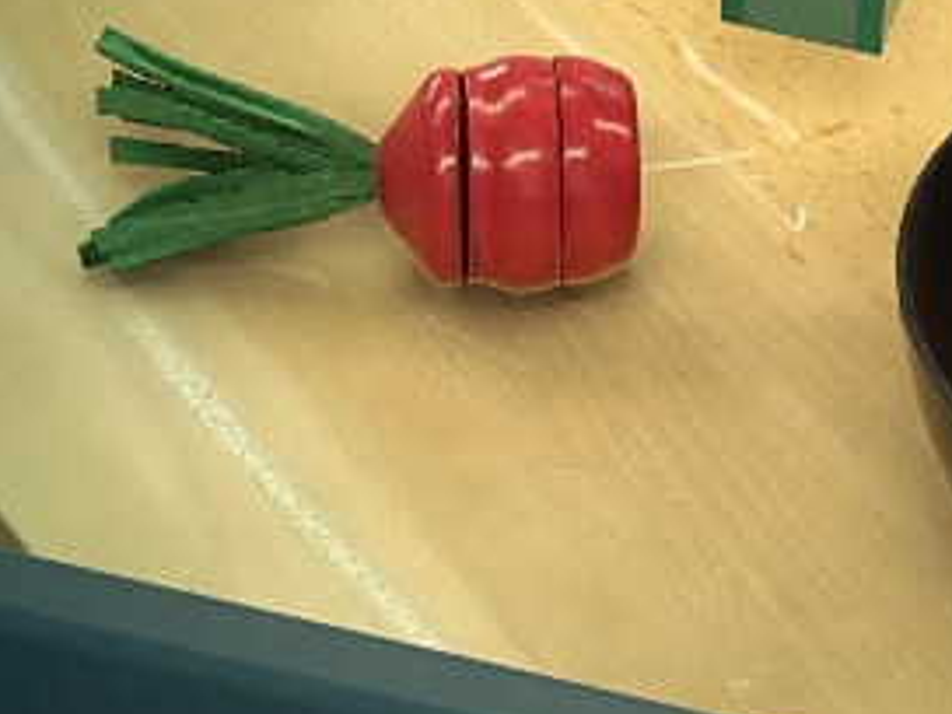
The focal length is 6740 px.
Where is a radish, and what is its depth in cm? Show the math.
Location: (558, 138)
Endpoints: (112, 148), (639, 183)
Apparent size = √((639 - 112)² + (183 - 148)²) = 528 px
Physical size ≈ 11.9 cm
Distance from the camera = focal length × physical size / apparent size = 6740 × 11.9 / 528 = 151.9 cm
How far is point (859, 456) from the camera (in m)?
1.435
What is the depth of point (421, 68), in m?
1.520
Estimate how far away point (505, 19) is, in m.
1.537
